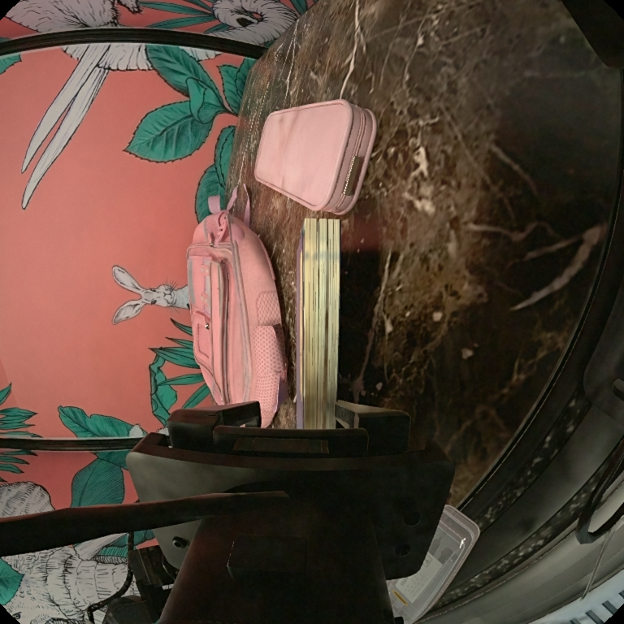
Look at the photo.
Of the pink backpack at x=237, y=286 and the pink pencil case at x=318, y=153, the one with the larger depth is the pink backpack.
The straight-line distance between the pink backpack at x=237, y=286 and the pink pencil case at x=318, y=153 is 17.8 centimeters.
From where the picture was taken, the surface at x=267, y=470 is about 7.1 centimeters away.
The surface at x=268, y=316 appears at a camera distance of 31.5 centimeters.
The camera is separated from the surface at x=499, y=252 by 11.3 centimeters.
